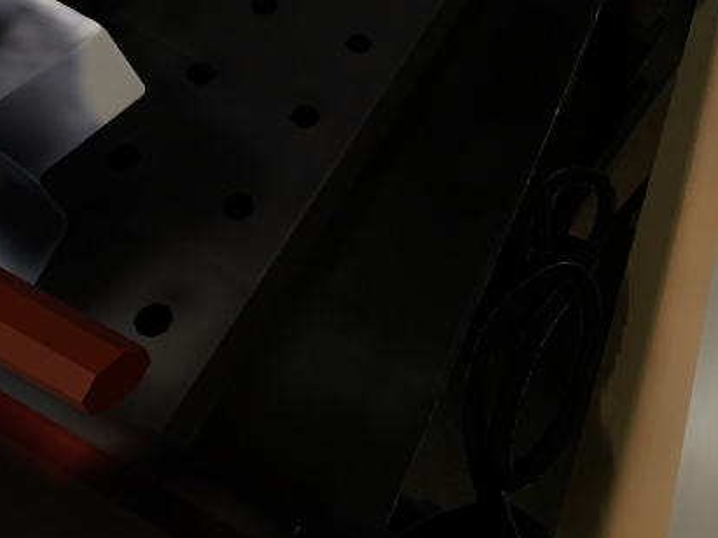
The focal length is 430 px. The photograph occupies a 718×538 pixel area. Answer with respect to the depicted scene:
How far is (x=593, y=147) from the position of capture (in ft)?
0.723

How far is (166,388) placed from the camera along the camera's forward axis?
0.079 metres

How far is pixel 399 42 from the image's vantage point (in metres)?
0.107

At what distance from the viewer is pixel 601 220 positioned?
96 mm

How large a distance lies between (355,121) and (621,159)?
0.747 meters

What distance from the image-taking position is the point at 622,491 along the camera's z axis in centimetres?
7.6

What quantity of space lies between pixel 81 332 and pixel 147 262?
0.030 meters

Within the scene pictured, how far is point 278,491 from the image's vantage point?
83mm

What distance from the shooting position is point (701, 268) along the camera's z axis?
90 mm

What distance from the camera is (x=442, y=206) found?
102mm

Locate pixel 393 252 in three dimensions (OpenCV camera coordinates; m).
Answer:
(0.011, -0.004, 0.099)

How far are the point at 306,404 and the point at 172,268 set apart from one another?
0.035 m

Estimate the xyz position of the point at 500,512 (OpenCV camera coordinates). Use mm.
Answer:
(26, 42, 70)

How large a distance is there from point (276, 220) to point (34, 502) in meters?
0.053

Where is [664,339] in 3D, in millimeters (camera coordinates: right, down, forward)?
(71, 16, 85)

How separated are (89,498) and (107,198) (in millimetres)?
59

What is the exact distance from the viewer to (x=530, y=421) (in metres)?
0.760
